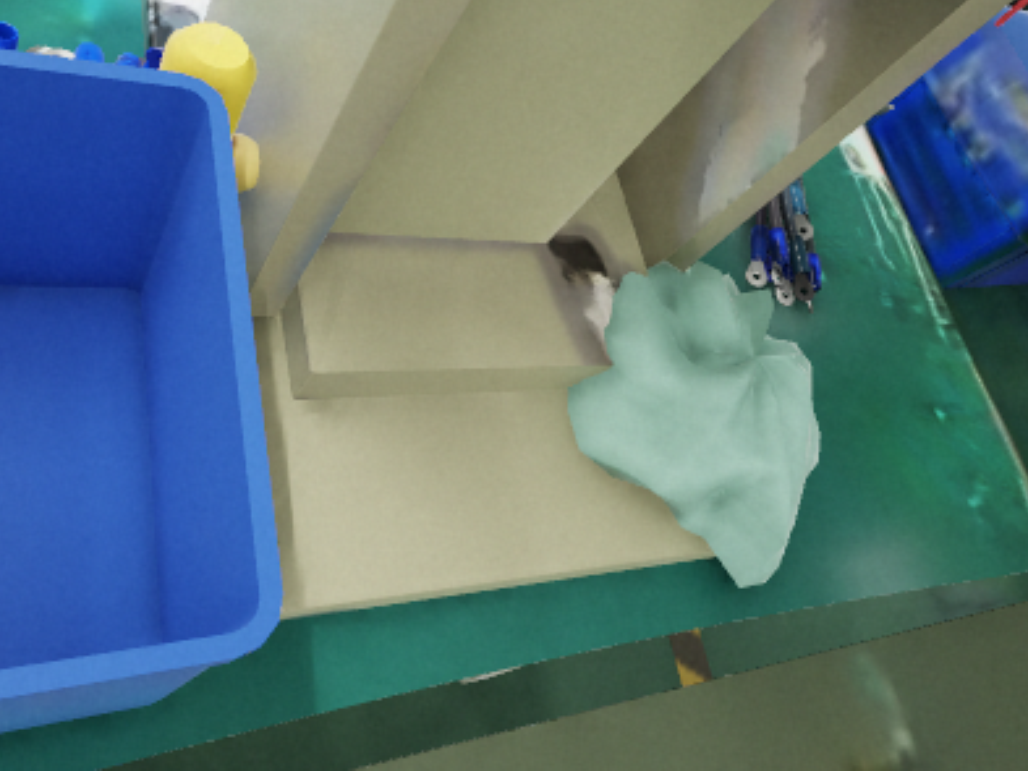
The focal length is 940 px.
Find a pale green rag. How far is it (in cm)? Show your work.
Position in the image: (670, 328)
Edge pixels: (609, 368), (813, 467)
Apparent size = √((813 − 609)² + (467 − 368)²) = 227 px
True size ≈ 11.8 cm
Depth = focal length × true size ÷ apparent size = 940 × 11.8 ÷ 227 = 48.9 cm
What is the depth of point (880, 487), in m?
0.561
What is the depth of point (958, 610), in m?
1.666
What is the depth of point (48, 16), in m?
0.449
